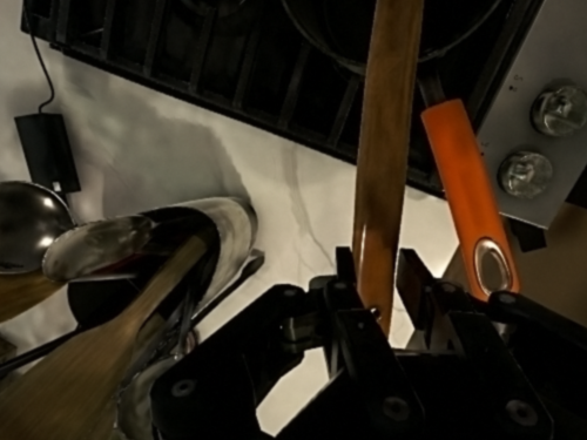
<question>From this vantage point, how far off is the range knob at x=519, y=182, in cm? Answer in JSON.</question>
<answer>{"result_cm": 35.8}</answer>
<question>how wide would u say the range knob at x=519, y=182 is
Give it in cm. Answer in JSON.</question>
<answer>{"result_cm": 5.1}</answer>
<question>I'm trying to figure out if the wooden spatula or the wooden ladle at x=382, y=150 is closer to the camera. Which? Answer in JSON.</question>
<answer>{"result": "wooden ladle"}</answer>
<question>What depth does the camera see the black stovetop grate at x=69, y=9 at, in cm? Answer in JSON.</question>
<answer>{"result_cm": 40.2}</answer>
